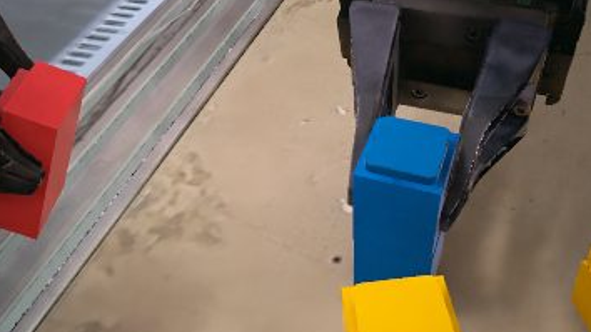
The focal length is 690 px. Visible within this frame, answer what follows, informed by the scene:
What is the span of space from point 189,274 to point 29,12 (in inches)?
12.43

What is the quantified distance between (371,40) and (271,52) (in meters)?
0.193

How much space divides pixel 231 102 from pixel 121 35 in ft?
0.412

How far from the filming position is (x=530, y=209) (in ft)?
1.105

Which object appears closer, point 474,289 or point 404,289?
point 404,289

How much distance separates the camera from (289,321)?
30.0cm

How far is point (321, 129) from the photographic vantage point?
1.304 ft

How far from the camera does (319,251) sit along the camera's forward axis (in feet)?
1.077

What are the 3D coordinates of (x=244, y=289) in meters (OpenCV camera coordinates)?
(-0.023, 0.056, 0.315)

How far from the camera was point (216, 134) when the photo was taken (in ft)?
1.321

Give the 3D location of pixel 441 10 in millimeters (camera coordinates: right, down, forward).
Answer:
(58, -62, 276)

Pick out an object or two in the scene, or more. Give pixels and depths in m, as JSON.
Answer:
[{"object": "red toy brick", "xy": [42, 92], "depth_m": 0.251}, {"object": "blue toy brick", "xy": [389, 211], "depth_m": 0.257}]

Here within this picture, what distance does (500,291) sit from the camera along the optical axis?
302 mm

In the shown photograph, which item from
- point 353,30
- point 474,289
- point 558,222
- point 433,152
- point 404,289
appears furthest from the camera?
point 558,222

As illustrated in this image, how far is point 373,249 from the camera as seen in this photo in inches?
10.92

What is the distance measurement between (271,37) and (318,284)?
219mm

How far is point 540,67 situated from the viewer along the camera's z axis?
10.67 inches
